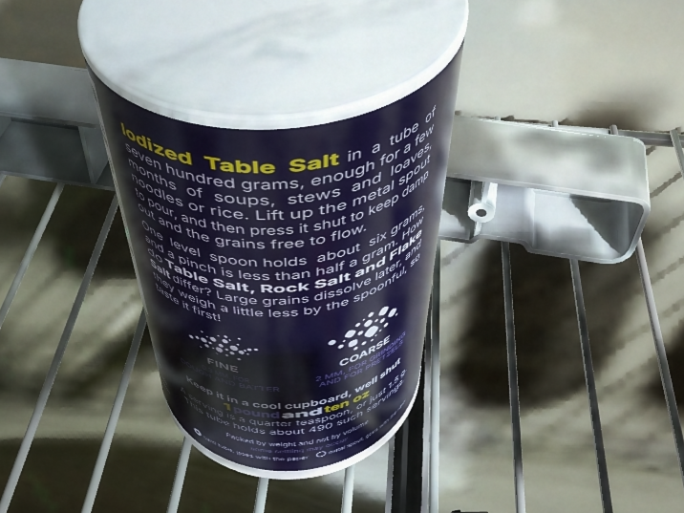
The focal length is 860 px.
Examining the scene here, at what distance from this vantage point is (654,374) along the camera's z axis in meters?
0.557

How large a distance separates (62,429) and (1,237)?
0.223 metres

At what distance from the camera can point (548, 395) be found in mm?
585

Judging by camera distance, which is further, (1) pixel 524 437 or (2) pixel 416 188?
(1) pixel 524 437

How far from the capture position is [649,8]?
36.8 cm

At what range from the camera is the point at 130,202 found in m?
0.195

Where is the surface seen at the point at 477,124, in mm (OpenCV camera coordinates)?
(50, -49, 324)

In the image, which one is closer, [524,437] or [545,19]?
[545,19]

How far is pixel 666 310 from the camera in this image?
0.511 meters

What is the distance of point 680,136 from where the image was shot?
38.0cm

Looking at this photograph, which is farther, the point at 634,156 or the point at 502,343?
the point at 502,343

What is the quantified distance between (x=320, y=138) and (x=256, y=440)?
0.110m

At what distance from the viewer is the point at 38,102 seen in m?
0.327

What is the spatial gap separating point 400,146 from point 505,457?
51.2cm

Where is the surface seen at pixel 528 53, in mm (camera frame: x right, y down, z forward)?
(83, -91, 389)

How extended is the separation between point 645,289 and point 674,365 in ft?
0.845

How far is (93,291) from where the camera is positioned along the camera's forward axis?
1.782ft

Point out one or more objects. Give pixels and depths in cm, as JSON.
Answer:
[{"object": "dark blue cylindrical container", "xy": [303, 349], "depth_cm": 21.2}]
